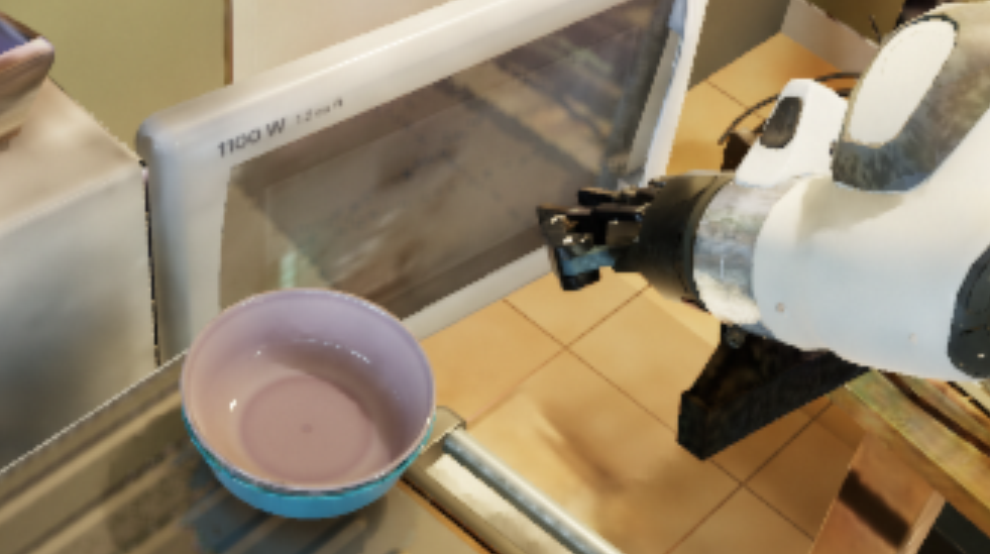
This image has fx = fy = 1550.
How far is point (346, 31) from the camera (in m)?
1.991
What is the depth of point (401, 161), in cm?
95.1
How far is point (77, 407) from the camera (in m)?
0.876
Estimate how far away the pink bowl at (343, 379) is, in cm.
70.2
